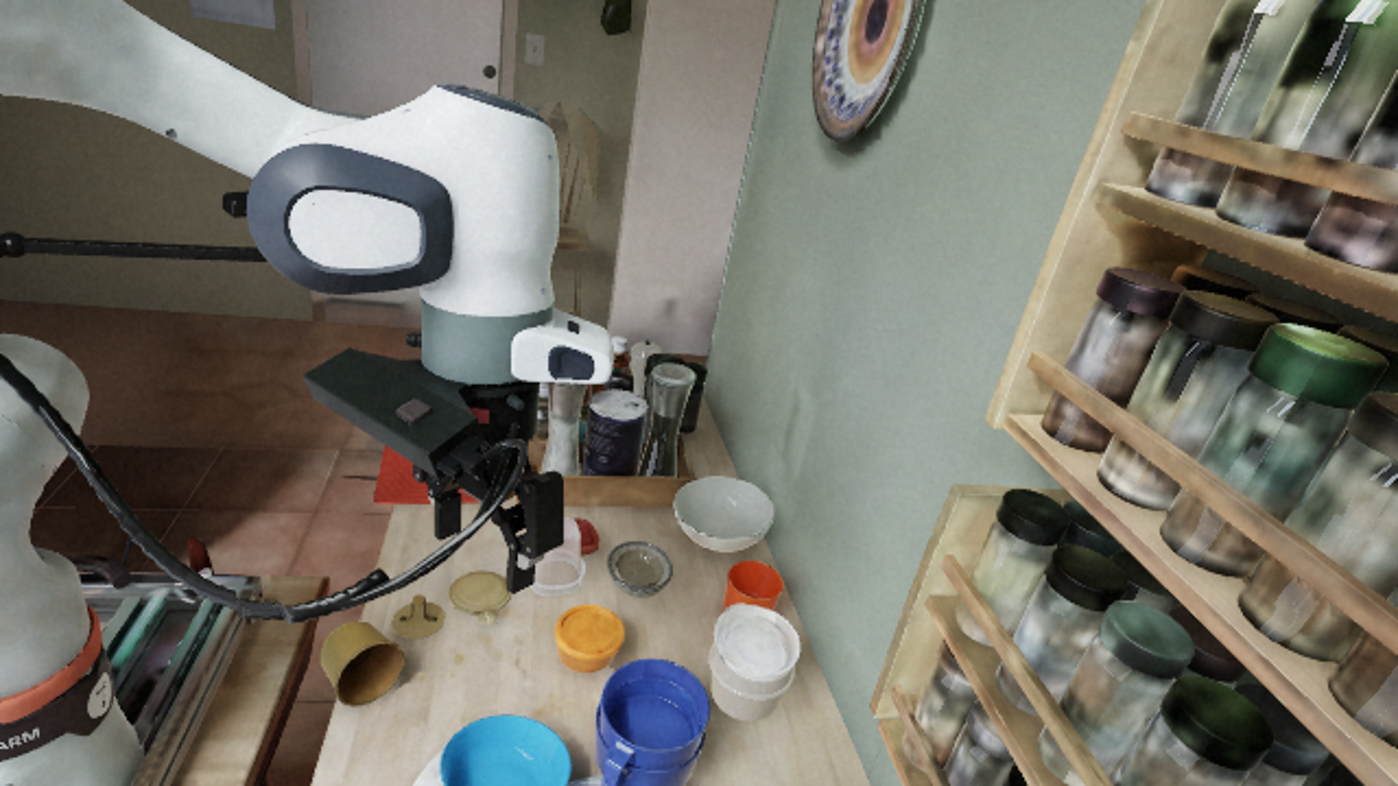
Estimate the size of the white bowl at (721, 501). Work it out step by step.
Actual span ~ 14.2 cm
Edges: (675, 497), (768, 529)
Span in the image = sqrt((768 - 675)**2 + (529 - 497)**2) = 98 px
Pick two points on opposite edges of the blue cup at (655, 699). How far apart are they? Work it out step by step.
Actual span ~ 11.1 cm
Edges: (655, 659), (655, 770)
Span in the image = 770 - 659 = 111 px
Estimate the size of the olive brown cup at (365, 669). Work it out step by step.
Actual span ~ 8.4 cm
Edges: (330, 634), (387, 691)
Span in the image = sqrt((387 - 330)**2 + (691 - 634)**2) = 81 px
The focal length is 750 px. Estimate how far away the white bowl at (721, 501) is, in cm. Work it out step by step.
Distance from the camera = focal length * actual span / span in the image = 750 * 14.2 / 98 = 108.7 cm
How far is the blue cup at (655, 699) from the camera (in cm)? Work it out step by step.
Distance from the camera = focal length * actual span / span in the image = 750 * 11.1 / 111 = 75.0 cm
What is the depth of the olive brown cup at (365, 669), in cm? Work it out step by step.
Distance from the camera = focal length * actual span / span in the image = 750 * 8.4 / 81 = 77.8 cm
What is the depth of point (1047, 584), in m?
0.425
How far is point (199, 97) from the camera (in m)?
0.479
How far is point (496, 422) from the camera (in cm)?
51.4
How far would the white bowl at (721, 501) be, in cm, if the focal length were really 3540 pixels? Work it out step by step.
Distance from the camera = focal length * actual span / span in the image = 3540 * 14.2 / 98 = 512.9 cm
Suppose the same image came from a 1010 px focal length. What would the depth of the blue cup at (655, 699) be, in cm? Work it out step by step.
Distance from the camera = focal length * actual span / span in the image = 1010 * 11.1 / 111 = 101.0 cm
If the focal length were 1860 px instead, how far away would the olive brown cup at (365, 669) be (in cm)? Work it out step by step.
Distance from the camera = focal length * actual span / span in the image = 1860 * 8.4 / 81 = 192.9 cm
